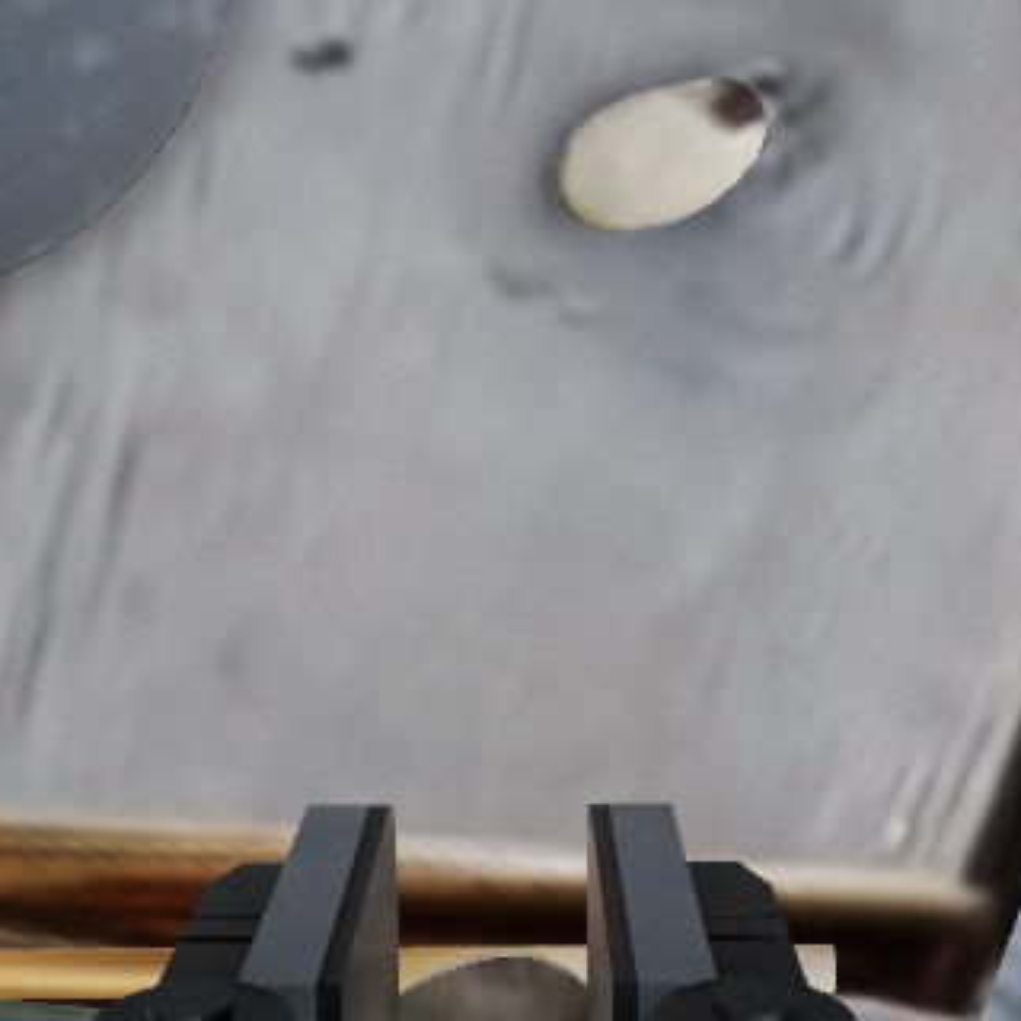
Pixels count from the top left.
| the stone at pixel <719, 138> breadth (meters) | 0.015 |
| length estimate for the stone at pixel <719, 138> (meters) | 0.025 |
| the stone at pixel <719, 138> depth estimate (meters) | 0.212 |
